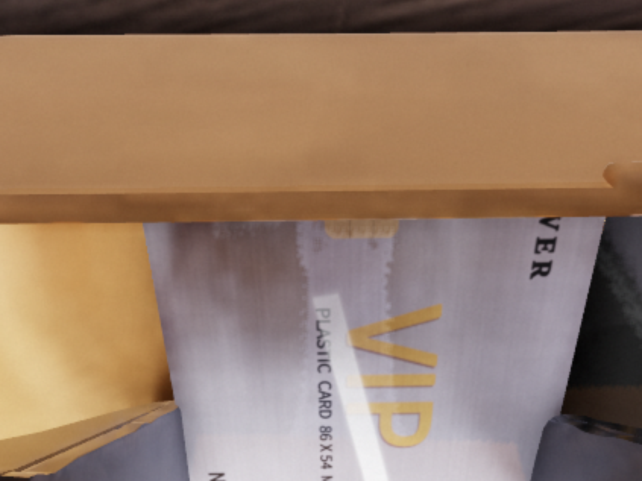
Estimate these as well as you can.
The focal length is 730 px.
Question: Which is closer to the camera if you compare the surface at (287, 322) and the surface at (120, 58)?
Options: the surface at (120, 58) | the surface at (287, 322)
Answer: the surface at (120, 58)

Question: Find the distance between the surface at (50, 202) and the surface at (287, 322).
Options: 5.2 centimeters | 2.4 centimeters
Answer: 5.2 centimeters

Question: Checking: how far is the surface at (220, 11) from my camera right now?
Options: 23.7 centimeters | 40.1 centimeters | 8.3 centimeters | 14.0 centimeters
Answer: 8.3 centimeters

